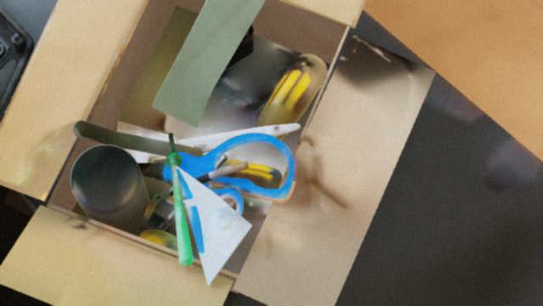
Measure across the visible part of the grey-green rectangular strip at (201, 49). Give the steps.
Real span ≈ 3.5 cm
Endpoints: (185, 40), (228, 64)
Span in pixels = √((228 - 185)² + (64 - 40)²) = 49 px
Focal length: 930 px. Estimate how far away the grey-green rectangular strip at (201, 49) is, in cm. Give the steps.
Depth = focal length · real span / span in pixels = 930 · 3.5 / 49 = 66.4 cm
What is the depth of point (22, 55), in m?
0.690
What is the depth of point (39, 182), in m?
0.582
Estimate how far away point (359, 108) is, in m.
0.599
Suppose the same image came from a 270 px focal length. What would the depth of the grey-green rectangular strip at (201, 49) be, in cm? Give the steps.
Depth = focal length · real span / span in pixels = 270 · 3.5 / 49 = 19.3 cm
